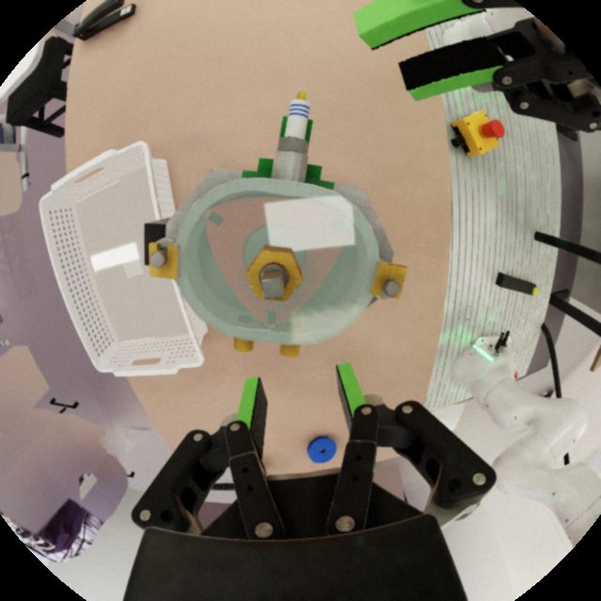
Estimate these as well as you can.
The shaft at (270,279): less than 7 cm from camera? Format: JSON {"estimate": false}
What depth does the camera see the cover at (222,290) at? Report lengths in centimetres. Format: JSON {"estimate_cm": 14.5}
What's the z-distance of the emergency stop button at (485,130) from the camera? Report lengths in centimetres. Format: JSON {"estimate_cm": 30.8}
